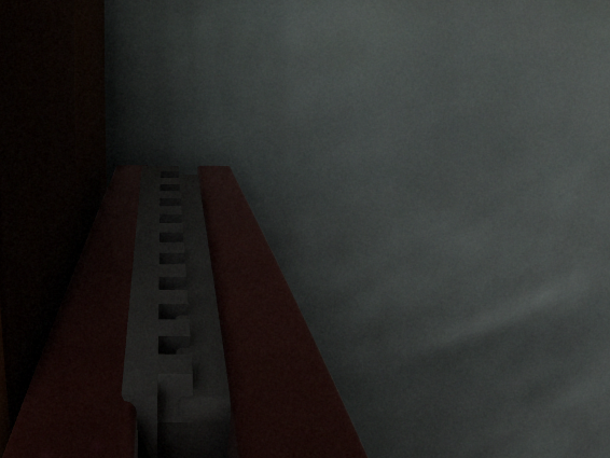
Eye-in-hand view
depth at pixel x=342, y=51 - 8.3cm
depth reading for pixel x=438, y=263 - 8.9cm
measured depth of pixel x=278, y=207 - 8.4cm
